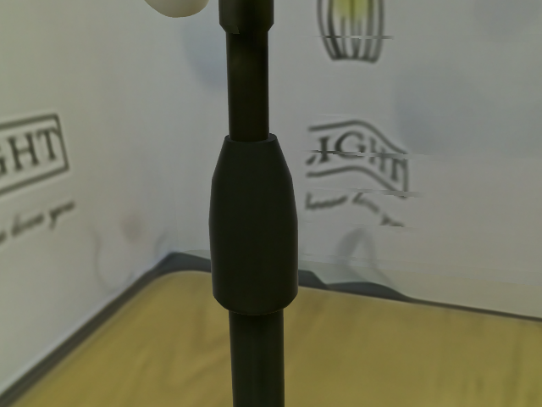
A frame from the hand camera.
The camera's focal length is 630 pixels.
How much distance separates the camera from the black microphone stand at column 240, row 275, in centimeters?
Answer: 16.3 centimeters.
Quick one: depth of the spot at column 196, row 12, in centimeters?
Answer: 22.2 centimeters.
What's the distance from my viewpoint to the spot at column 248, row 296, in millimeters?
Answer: 165 millimeters.
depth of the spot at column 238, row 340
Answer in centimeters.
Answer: 17.6 centimeters.
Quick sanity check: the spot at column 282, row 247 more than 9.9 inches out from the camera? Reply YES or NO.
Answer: NO.
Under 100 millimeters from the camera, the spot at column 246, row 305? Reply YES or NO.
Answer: NO.
